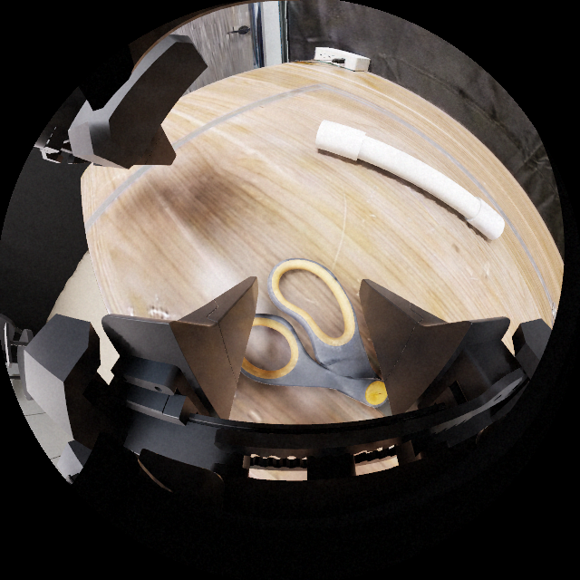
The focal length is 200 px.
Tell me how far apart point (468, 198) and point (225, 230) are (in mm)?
245

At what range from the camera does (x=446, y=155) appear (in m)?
0.19

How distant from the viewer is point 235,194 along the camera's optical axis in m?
0.16

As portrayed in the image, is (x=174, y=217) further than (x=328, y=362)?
Yes

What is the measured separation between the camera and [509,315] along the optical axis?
0.446 feet

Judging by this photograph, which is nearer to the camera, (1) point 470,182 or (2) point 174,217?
(2) point 174,217

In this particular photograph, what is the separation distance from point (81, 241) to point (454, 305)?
2.10 m

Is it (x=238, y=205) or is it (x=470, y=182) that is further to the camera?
(x=470, y=182)

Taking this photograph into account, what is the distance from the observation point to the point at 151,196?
0.17m

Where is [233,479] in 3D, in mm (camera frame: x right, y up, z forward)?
(-7, -23, 16)

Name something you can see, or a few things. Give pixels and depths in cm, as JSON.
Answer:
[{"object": "scissors", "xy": [354, 383], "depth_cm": 11.4}, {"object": "white power outlet box", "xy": [342, 66], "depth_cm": 28.5}, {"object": "white tube", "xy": [345, 142], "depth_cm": 15.2}]

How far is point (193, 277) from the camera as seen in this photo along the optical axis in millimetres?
145

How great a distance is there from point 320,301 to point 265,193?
10.5 centimetres

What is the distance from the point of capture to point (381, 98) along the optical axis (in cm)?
23.4

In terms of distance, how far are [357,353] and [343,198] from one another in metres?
0.13

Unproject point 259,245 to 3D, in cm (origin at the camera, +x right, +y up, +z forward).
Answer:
(-2.3, 3.4, 15.1)

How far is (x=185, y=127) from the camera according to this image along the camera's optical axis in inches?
7.93

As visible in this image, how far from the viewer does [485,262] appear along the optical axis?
5.95 inches
